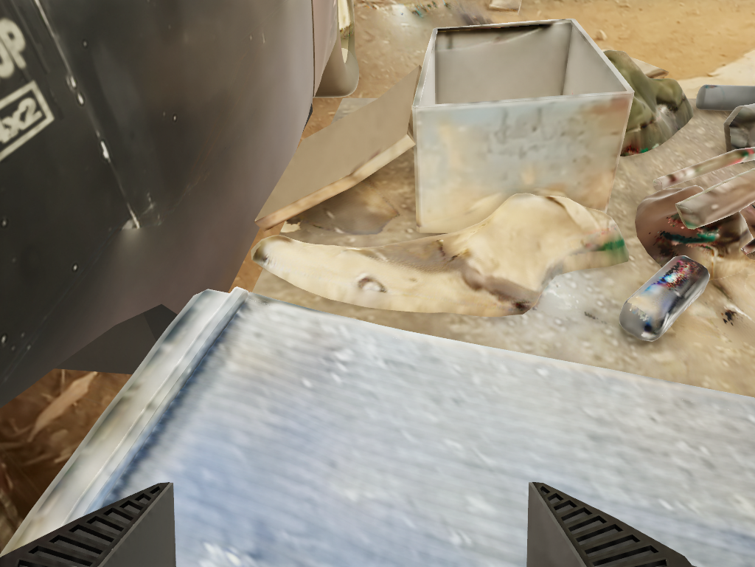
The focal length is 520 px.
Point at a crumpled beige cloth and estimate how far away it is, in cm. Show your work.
Position in the image: (470, 263)
Edge pixels: (306, 290), (622, 236)
Span in the image = sqrt((622 - 306)^2 + (290 - 236)^2) = 321 px
Physical span: about 32.9 cm
Depth = focal length * physical span / span in the image = 520 * 32.9 / 321 = 53.3 cm
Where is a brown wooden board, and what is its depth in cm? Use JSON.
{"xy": [374, 125], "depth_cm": 63.0}
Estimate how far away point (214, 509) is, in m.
0.318
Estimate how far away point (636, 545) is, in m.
0.125
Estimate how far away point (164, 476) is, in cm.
33.6
